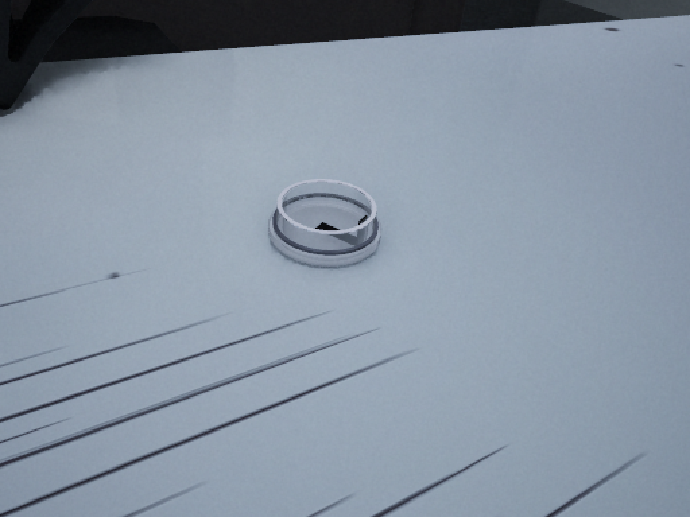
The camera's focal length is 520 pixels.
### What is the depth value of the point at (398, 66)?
254 mm.

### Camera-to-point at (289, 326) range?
111 mm.

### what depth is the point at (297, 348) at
107 mm.

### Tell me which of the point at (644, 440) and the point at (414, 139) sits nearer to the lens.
The point at (644, 440).

